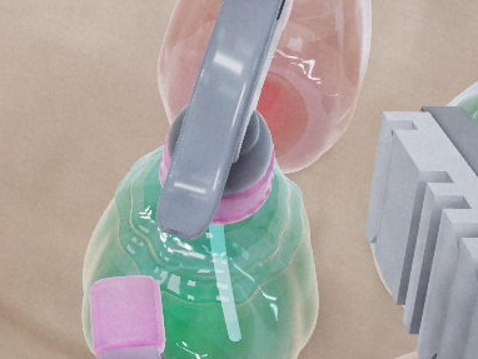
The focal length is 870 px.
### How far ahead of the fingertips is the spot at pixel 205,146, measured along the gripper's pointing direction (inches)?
4.4 inches

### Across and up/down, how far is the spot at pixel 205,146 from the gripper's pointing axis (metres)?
right 0.012 metres and down 0.047 metres

